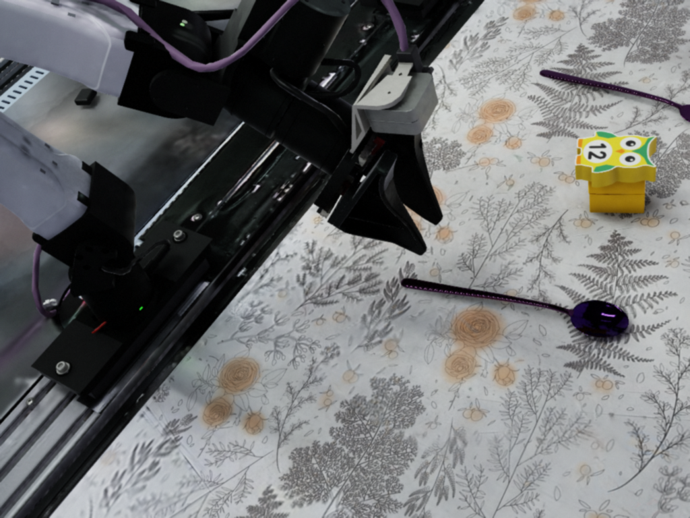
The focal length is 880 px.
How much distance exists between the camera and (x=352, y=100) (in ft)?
3.40

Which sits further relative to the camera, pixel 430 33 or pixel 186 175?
pixel 430 33

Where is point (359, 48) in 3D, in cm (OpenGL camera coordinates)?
(1.8, 26.2, -110.0)

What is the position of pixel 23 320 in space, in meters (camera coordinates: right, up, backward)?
(-0.335, -0.064, -0.921)

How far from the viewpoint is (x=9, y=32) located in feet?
2.02

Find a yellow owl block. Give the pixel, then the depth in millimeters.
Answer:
[605, 152], 801 millimeters

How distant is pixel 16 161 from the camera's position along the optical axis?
0.70 m

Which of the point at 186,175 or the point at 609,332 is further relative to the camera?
the point at 186,175

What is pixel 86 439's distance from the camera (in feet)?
2.66

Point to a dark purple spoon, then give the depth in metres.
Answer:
(613, 318), 0.763 metres

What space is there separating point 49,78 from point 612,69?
2.448ft

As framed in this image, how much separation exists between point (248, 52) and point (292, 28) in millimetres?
41

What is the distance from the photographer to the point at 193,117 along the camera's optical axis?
0.67 m

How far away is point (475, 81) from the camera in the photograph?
101.2cm

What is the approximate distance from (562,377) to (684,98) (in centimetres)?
36.4

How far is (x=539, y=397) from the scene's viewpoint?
28.87 inches

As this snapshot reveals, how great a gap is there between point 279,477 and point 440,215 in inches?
10.23

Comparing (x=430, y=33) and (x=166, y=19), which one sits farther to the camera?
(x=430, y=33)

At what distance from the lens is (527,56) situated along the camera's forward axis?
1.02 metres
